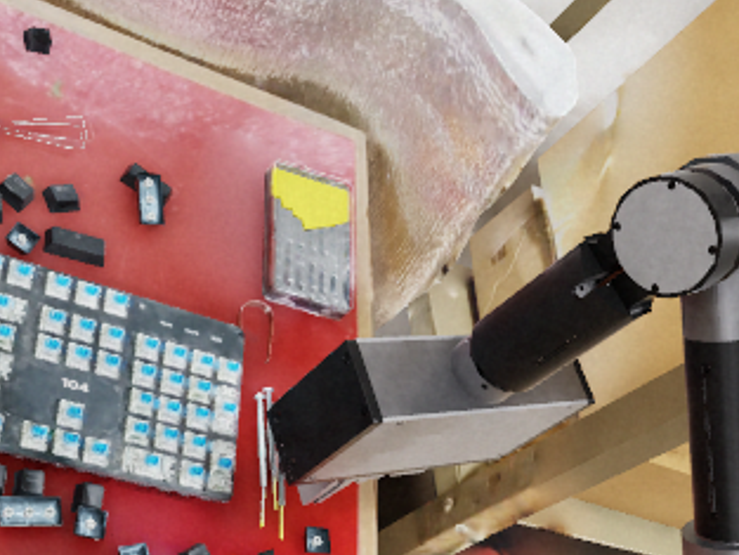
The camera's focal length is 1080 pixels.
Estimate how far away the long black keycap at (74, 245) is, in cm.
70.2
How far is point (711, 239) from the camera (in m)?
0.43
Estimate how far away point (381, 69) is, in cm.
88.5
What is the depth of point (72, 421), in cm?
64.5
